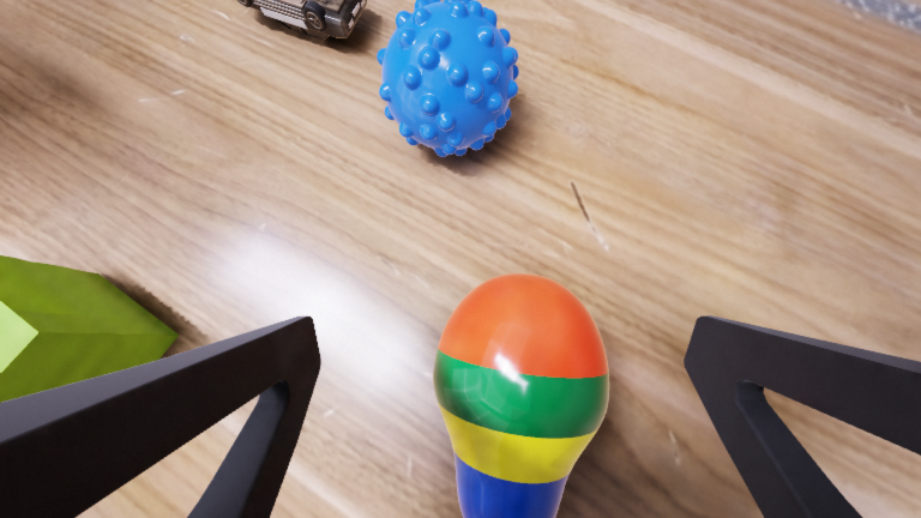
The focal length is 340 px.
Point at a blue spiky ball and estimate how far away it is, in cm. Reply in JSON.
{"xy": [449, 67], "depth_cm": 12.6}
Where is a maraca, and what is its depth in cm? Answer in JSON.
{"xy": [533, 379], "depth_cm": 9.4}
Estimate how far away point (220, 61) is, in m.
0.190
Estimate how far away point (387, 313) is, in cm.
15.8
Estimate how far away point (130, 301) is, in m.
0.156
